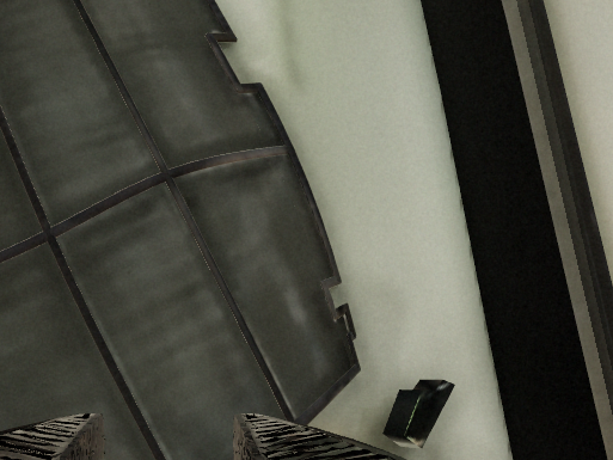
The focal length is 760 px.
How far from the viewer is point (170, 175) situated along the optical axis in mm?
289

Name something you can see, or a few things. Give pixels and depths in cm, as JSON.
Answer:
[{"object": "long black plastic strip", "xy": [513, 159], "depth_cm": 30.5}]

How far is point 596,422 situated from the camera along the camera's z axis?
0.264 metres

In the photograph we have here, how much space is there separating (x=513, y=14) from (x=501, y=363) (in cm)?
13.9

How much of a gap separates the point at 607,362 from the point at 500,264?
5.2 centimetres

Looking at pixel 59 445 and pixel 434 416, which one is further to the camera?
pixel 434 416

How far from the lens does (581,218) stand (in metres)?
0.320

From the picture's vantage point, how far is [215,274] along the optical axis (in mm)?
275

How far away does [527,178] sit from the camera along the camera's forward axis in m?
0.298

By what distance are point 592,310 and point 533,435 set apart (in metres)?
0.052

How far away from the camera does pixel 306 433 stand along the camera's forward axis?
14.5 centimetres

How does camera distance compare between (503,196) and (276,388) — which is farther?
(503,196)

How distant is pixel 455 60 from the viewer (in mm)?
342

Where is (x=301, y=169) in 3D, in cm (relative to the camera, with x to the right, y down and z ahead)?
(-0.3, -2.6, 33.0)

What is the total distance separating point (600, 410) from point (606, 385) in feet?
0.078

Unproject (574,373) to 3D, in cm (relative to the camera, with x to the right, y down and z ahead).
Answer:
(9.0, 4.9, 27.4)

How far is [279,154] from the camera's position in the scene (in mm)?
327
